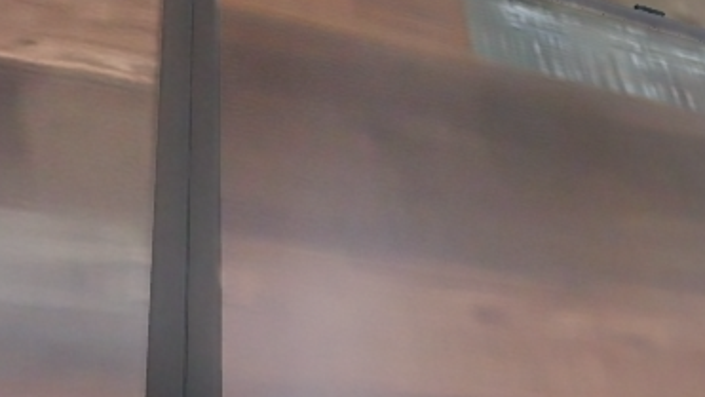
**Please give distance of the surface at (225,38) from the surface at (694,302).**
21.2 cm

**How much larger is the depth of the surface at (225,0) than that of the surface at (84,371)?**
9.8 cm

**What's the camera depth reading for the surface at (557,230)?**
29.8 cm

